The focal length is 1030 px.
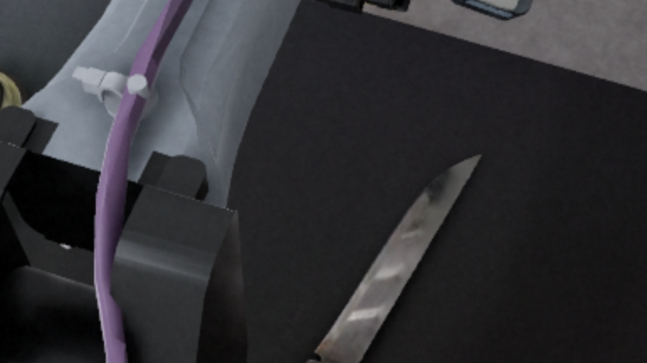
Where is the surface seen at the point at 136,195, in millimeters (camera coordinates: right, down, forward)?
(-52, 4, 285)

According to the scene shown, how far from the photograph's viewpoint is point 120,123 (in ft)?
0.918

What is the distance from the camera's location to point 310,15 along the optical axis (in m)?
0.681

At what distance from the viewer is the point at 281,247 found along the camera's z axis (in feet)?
2.053

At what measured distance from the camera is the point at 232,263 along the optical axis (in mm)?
287

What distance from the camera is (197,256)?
26.4 centimetres

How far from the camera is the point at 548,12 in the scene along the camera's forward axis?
0.680m

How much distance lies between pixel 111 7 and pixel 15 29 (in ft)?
1.307

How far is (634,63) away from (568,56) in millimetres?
42

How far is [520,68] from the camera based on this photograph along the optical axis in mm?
663

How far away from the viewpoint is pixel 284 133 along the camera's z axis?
0.652 metres

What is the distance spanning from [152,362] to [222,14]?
10.7 centimetres

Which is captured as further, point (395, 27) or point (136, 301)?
point (395, 27)

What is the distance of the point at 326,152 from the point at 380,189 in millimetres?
42

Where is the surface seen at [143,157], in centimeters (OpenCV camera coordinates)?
(-5.0, -0.7, 28.3)

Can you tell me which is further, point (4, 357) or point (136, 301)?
point (4, 357)

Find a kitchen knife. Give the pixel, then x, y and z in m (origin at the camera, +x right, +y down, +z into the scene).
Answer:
(410, 242), at (0.053, 0.037, 0.621)

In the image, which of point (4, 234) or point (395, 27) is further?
point (395, 27)
